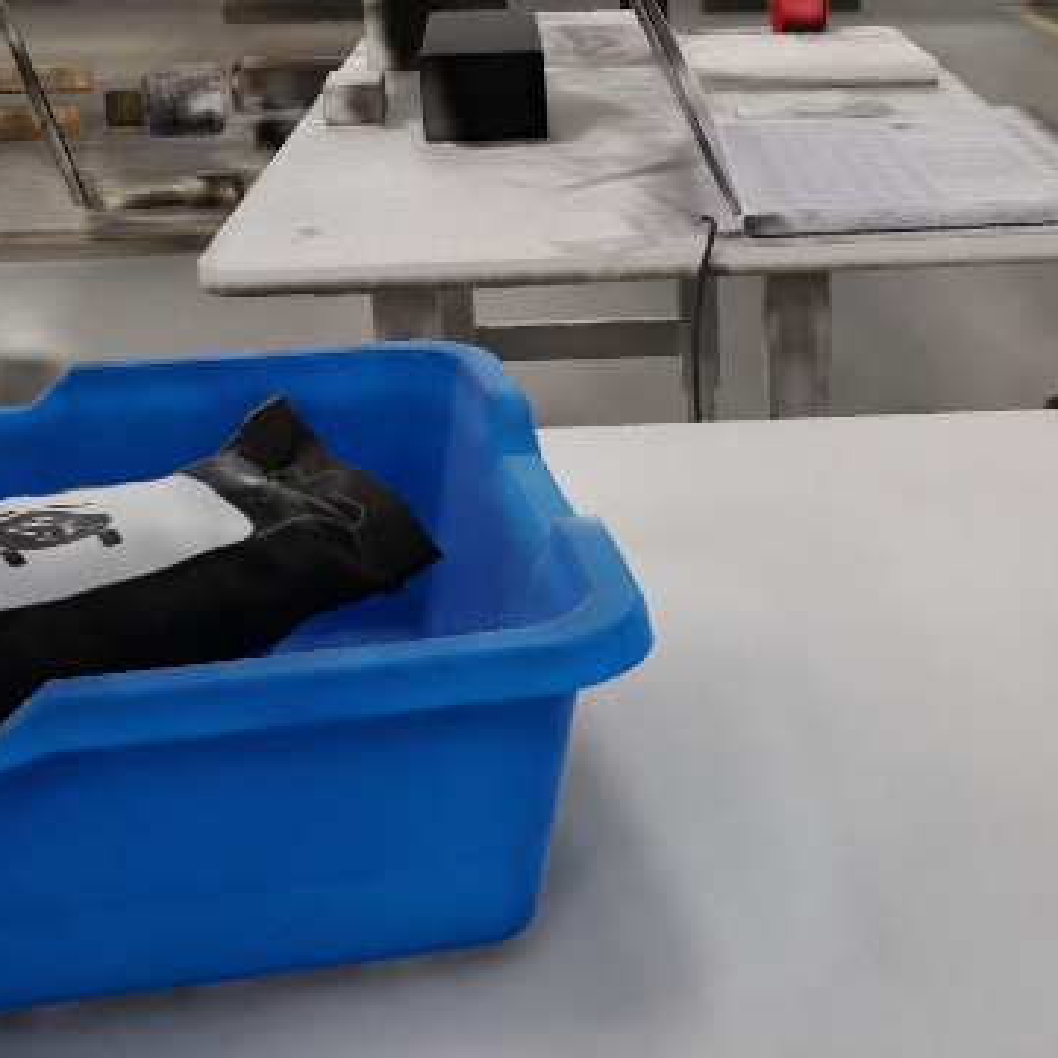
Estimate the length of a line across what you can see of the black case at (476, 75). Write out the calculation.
Actual span ≈ 9.7 cm
Endpoints: (420, 78), (543, 73)
Span in the image = √((543 - 420)² + (78 - 73)²) = 123 px
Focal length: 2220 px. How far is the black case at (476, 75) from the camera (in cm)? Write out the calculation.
Distance = focal length · actual span / span in the image = 2220 · 9.7 / 123 = 175.1 cm
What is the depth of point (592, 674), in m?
0.421
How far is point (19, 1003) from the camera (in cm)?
43.7
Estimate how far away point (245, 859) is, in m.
0.433
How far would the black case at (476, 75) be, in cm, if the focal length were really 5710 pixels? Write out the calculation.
Distance = focal length · actual span / span in the image = 5710 · 9.7 / 123 = 450.3 cm
